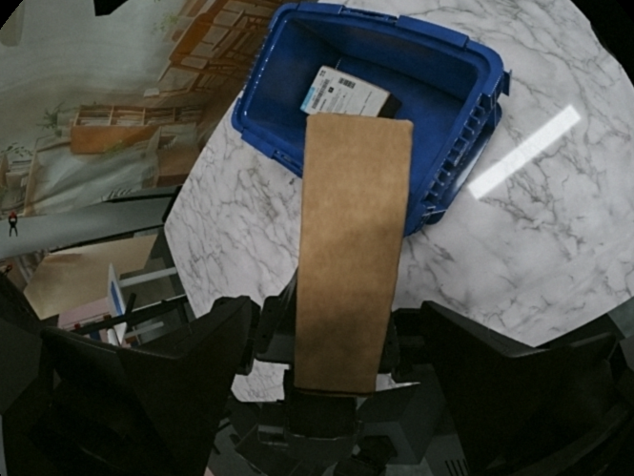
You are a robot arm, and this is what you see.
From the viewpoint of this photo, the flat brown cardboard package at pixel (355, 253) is 8.1 cm away.
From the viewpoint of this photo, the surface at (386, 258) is 8.1 cm away.
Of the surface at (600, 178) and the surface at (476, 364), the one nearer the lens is the surface at (476, 364).
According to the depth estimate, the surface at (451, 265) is 33.6 cm from the camera.
